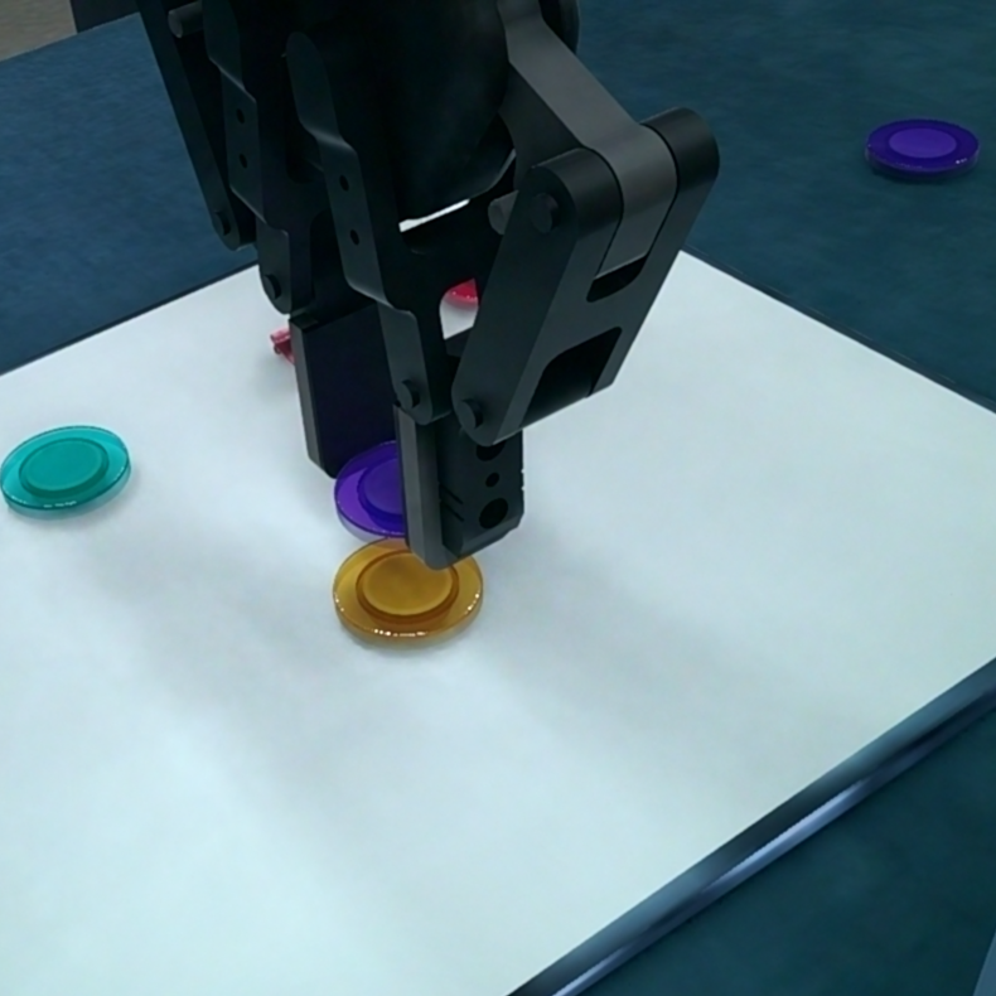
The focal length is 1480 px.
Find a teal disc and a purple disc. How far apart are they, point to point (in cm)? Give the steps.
Teal disc: at (29, 474), depth ≈ 34.1 cm
Purple disc: at (947, 143), depth ≈ 42.4 cm
Difference in the image plane ≈ 26.4 cm
Depth difference = 42.4 − 34.1 = 8.3 cm
Distance = √(difference in the image plane² + depth difference²) = √(26.4² + 8.3²) = 27.7 cm
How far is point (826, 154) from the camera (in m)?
0.44
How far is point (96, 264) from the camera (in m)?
0.44
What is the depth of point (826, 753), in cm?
26.3
